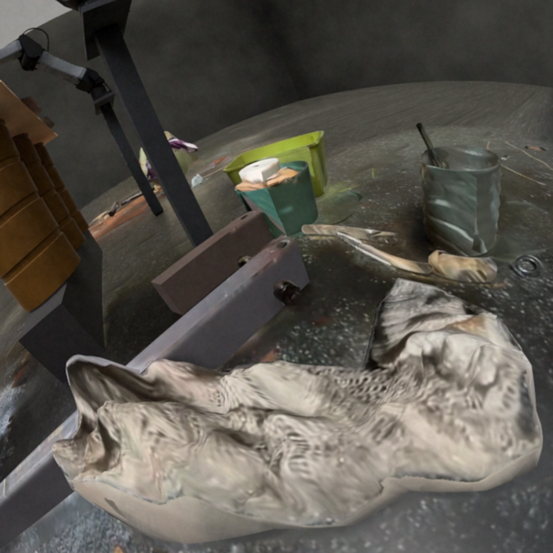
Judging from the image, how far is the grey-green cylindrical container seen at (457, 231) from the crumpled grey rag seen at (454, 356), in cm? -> 20.8 centimetres.
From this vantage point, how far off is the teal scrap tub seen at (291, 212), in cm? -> 48.3 centimetres.
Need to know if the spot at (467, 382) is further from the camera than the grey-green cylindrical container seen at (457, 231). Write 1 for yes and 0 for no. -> 0
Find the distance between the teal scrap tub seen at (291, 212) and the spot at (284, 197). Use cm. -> 3.3 centimetres.
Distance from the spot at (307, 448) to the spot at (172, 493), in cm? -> 10.6 centimetres.
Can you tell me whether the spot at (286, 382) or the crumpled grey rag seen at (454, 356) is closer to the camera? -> The crumpled grey rag seen at (454, 356).
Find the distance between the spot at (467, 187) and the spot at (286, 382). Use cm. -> 29.1 centimetres.
